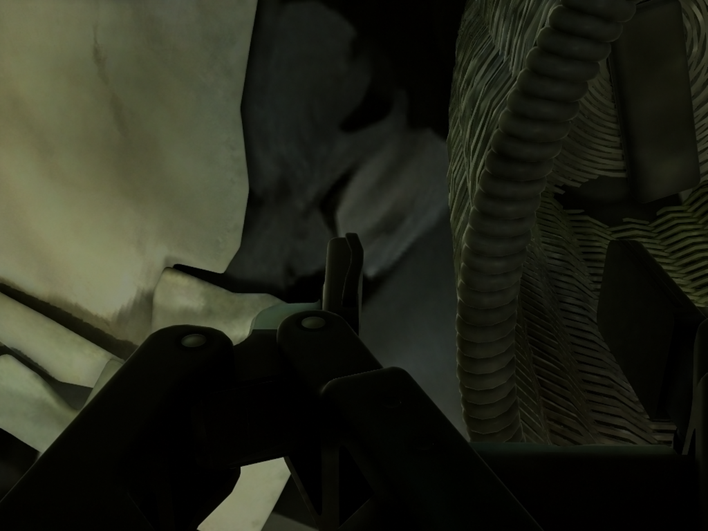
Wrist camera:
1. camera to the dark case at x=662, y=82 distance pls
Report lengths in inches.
15
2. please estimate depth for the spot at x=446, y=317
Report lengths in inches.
16
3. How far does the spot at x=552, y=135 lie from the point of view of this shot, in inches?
5
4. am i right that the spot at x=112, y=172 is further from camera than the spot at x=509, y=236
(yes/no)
Yes.
